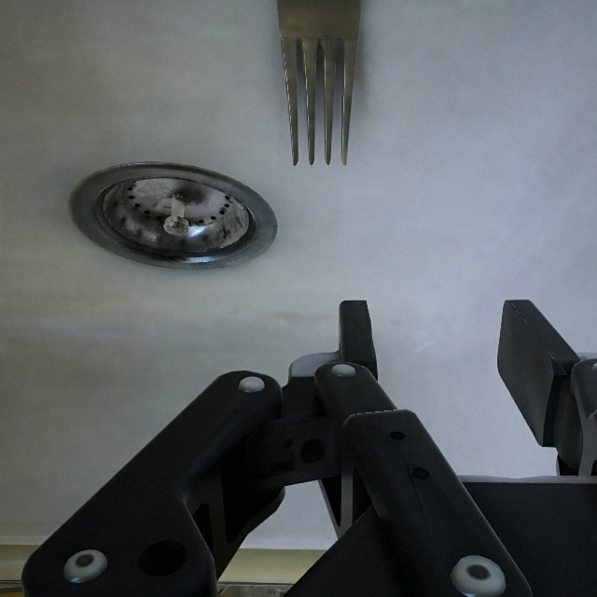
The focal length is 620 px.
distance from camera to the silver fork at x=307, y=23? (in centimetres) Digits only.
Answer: 21.3
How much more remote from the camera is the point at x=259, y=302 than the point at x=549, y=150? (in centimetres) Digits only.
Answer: 16.2
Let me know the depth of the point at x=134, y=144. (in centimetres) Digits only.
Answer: 28.2
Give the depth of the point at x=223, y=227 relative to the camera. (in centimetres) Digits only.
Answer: 37.4
